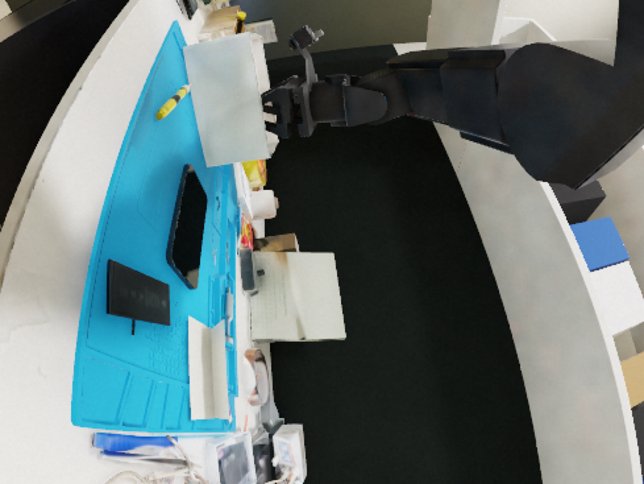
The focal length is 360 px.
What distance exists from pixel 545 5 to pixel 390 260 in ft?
4.320

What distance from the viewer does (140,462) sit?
19.8cm

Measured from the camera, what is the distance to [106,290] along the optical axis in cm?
21.4

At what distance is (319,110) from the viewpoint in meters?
0.438

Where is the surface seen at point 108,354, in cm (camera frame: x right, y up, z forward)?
(-14.2, -7.7, 20.3)

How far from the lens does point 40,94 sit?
521mm

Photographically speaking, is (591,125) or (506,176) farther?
(506,176)

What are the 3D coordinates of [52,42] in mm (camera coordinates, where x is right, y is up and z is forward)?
(-483, 349, 439)

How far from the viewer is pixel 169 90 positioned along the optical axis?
0.357 m

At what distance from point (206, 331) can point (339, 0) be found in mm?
1194

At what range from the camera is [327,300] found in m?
0.640

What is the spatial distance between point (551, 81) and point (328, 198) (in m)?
0.741

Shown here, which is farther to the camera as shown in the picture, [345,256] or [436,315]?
[345,256]

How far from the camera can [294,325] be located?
0.604 metres

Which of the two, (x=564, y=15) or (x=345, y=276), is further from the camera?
(x=564, y=15)

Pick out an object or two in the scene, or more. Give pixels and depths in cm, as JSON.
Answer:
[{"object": "folded cream sheet", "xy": [207, 354], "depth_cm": 37.1}, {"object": "black phone screen", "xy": [188, 236], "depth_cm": 36.2}, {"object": "black battery", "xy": [146, 293], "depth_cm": 26.4}, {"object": "white box", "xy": [229, 95], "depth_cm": 42.3}]

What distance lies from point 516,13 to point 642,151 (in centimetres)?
94.7

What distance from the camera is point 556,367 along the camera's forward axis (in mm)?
510
